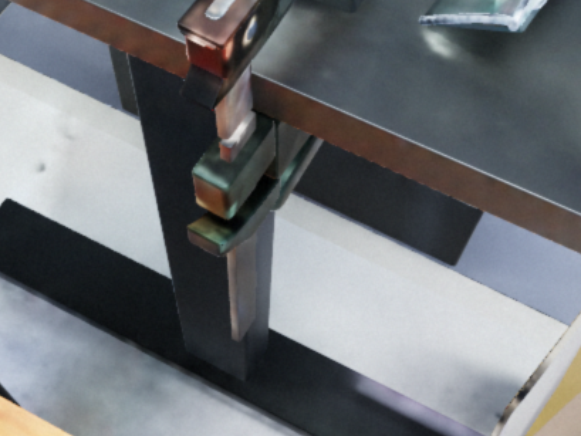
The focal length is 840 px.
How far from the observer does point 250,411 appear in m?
0.947

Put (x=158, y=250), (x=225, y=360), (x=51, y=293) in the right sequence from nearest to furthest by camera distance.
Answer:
(x=225, y=360), (x=51, y=293), (x=158, y=250)

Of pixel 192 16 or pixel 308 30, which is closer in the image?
pixel 192 16

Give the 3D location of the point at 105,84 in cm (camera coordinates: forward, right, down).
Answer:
(114.8, -25.4, -18.3)

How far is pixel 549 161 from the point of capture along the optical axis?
0.910 ft

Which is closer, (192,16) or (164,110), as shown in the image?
(192,16)

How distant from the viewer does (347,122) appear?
0.942 feet

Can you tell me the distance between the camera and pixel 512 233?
1066 mm

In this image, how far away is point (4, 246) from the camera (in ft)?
3.238

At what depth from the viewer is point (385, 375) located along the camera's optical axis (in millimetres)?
973

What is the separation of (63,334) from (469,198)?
0.778m

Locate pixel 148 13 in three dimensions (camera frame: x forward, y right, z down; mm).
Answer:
(302, -51, -74)

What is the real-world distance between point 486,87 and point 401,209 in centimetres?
69.9

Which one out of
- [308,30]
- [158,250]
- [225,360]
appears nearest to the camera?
[308,30]

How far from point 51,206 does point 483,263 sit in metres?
0.548

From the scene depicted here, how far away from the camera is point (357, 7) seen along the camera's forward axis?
30.5 cm

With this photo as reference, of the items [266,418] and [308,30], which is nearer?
[308,30]

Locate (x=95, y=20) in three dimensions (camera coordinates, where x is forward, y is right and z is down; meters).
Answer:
(0.311, -0.072, -0.073)

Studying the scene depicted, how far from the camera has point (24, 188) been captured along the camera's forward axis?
3.509 ft

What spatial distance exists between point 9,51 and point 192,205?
0.683 meters

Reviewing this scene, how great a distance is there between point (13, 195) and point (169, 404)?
1.127 ft

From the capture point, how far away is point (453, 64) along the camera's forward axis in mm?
296

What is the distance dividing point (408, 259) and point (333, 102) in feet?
2.549
